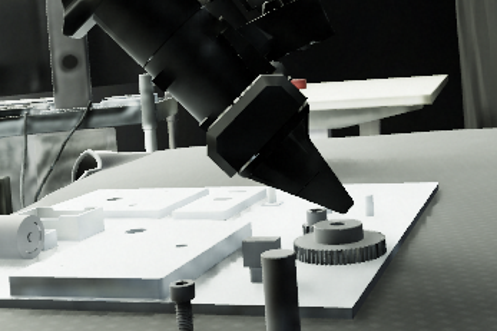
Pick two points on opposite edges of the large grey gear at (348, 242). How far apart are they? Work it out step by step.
Real size ≈ 6.3 cm
Opposite edges: (292, 242), (386, 242)
Apparent size = 386 − 292 = 94 px
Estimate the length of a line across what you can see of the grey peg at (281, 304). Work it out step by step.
Real size ≈ 1.6 cm
Opposite edges: (265, 306), (299, 303)
Apparent size = √((299 − 265)² + (306 − 303)²) = 34 px
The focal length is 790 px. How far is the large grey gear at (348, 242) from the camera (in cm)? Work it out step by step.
Distance = focal length × real size / apparent size = 790 × 6.3 / 94 = 52.9 cm
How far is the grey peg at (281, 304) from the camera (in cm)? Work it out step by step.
Distance = focal length × real size / apparent size = 790 × 1.6 / 34 = 37.2 cm
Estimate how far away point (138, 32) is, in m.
0.492
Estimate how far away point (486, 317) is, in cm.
40.5
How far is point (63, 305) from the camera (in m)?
0.469
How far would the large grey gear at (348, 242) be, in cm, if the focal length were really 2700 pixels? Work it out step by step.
Distance = focal length × real size / apparent size = 2700 × 6.3 / 94 = 181.0 cm
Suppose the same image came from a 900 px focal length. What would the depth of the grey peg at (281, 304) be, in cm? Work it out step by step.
Distance = focal length × real size / apparent size = 900 × 1.6 / 34 = 42.4 cm
